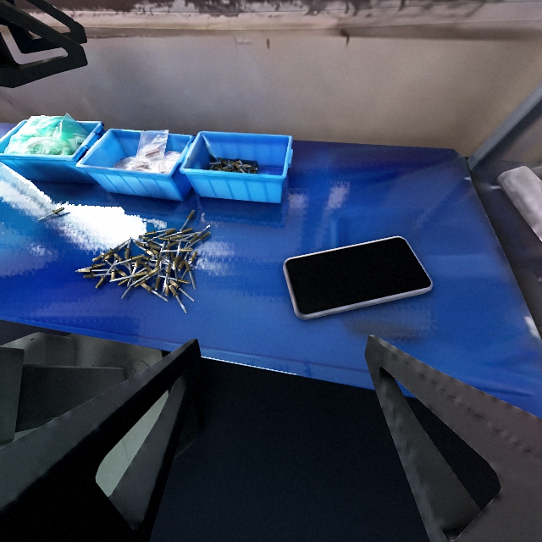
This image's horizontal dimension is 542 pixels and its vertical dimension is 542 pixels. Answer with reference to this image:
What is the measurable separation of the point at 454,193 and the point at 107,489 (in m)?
1.028

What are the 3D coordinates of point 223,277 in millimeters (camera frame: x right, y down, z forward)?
(-60, 8, 260)

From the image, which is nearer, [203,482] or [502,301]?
[502,301]

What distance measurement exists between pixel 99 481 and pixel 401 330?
85.2cm

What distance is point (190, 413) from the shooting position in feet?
2.373

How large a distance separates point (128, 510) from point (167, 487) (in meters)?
1.001

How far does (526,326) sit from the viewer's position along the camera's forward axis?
22.2 cm

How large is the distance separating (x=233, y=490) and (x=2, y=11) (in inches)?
44.53

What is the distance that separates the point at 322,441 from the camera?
76.3 centimetres

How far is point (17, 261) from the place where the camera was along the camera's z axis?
282 millimetres

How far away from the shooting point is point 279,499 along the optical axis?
697 mm

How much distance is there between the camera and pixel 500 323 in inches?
8.82

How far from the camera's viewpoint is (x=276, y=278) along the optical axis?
25.8 centimetres

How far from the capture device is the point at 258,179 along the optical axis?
0.907 feet

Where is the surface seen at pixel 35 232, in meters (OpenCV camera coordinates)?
(-0.352, -0.058, 0.304)

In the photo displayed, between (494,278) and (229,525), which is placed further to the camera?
(229,525)

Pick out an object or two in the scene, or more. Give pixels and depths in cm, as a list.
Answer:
- blue bin (233,147): 32.9 cm
- black phone (339,287): 23.7 cm

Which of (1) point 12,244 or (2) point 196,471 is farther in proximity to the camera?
(2) point 196,471
